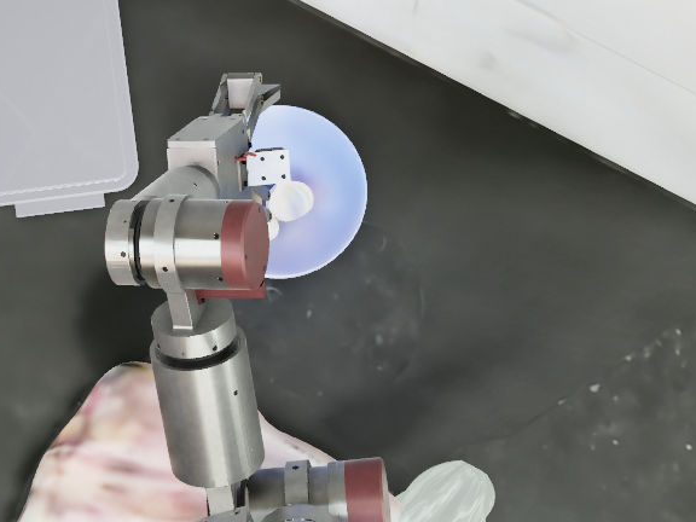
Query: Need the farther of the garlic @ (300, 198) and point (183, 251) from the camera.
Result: garlic @ (300, 198)
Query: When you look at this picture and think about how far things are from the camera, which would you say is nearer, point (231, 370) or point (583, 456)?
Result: point (231, 370)
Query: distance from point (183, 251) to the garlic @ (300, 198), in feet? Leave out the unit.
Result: 1.5
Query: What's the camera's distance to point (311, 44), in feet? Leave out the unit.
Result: 8.8
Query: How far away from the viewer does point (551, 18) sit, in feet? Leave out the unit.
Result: 7.8
